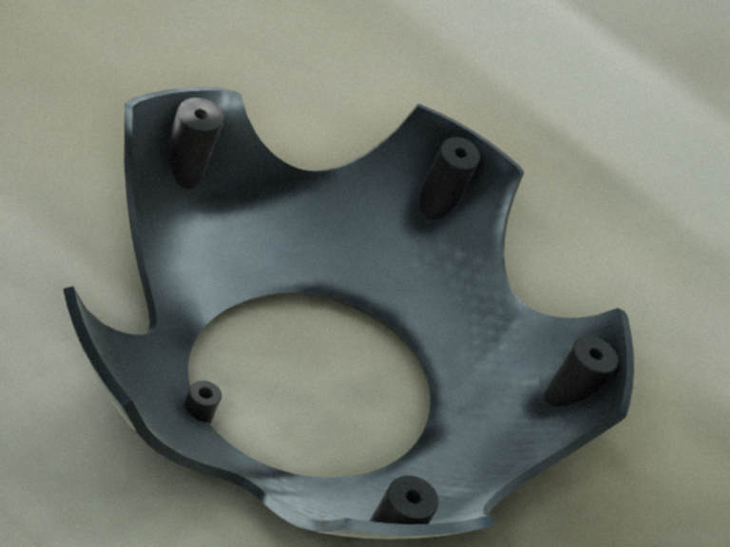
Query: Give the depth of pixel 719,31 relative to the camera. Roughly is fine.
Result: about 20 inches
Query: If I'm looking through this camera, how far away is the dark grey curved component at 218,239? Roughly is fine.
Result: about 16 inches
Query: From this vantage point, how far off is pixel 55,58? Roughly is fine.
Result: about 17 inches
Query: What's the camera depth reading for pixel 462,61? Roughly is fine.
Result: about 19 inches
